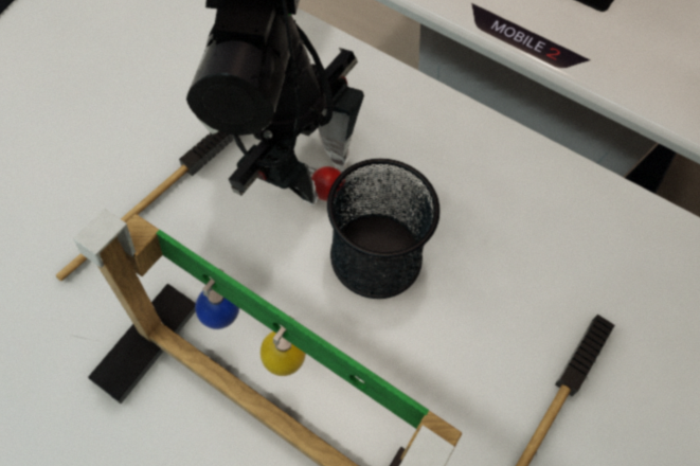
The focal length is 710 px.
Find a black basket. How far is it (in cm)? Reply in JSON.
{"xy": [365, 246], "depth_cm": 66.0}
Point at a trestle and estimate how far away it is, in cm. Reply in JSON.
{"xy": [141, 353], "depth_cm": 59.4}
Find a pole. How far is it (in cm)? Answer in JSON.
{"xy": [189, 164], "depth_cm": 69.3}
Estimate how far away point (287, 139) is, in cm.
59.1
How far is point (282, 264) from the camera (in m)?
0.652
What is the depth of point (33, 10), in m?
0.832
